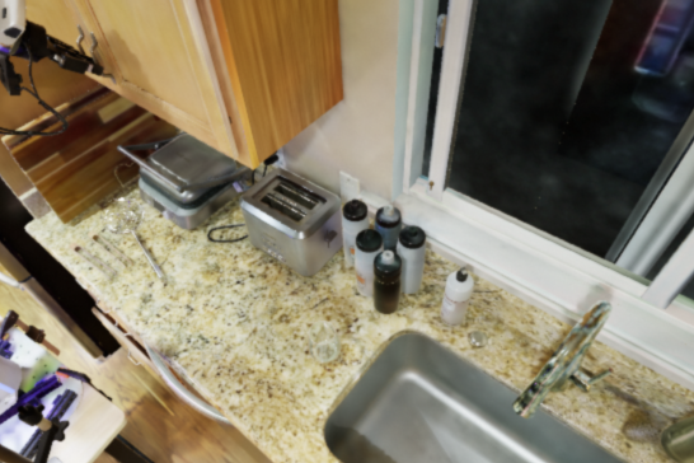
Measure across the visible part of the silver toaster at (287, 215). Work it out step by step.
Physical size ≈ 31.7 cm
Endpoints: (246, 190), (340, 248)
Size in pixels = sqrt((340 - 246)^2 + (248 - 190)^2) = 110 px
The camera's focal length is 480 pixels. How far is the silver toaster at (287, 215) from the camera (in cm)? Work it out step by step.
Distance from the camera = focal length * physical size / size in pixels = 480 * 31.7 / 110 = 138.3 cm
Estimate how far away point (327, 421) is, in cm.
120.5
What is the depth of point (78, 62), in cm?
101.6
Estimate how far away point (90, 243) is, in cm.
157.8
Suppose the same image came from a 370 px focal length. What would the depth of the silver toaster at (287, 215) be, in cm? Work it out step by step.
Distance from the camera = focal length * physical size / size in pixels = 370 * 31.7 / 110 = 106.6 cm
